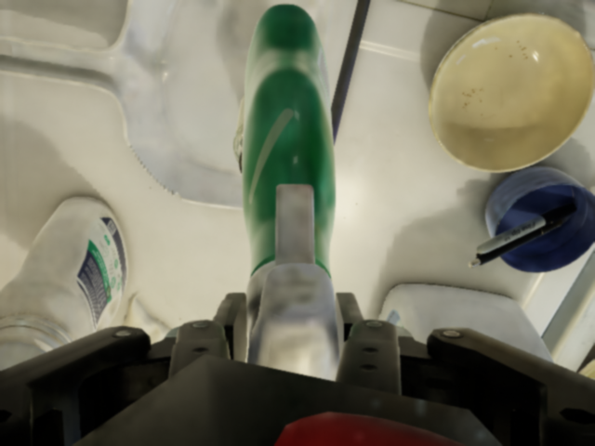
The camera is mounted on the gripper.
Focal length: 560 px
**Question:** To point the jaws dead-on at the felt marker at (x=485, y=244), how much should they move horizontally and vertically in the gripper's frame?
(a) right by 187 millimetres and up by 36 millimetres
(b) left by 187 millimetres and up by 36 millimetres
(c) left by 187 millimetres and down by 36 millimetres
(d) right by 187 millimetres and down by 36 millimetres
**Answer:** (d) right by 187 millimetres and down by 36 millimetres

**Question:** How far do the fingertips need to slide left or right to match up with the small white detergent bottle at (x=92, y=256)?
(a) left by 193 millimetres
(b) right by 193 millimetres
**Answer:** (a) left by 193 millimetres

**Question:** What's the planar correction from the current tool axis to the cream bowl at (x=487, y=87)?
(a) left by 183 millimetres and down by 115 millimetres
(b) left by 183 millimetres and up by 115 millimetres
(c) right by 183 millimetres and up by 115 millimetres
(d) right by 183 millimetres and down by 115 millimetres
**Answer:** (c) right by 183 millimetres and up by 115 millimetres

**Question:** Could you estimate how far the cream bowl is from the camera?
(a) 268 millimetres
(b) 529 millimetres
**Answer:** (b) 529 millimetres

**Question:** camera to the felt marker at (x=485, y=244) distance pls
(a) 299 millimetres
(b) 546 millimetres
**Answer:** (b) 546 millimetres

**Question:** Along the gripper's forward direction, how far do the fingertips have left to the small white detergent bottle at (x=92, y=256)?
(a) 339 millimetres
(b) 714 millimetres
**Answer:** (a) 339 millimetres

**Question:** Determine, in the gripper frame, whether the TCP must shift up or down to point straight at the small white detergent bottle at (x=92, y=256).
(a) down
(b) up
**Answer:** (a) down

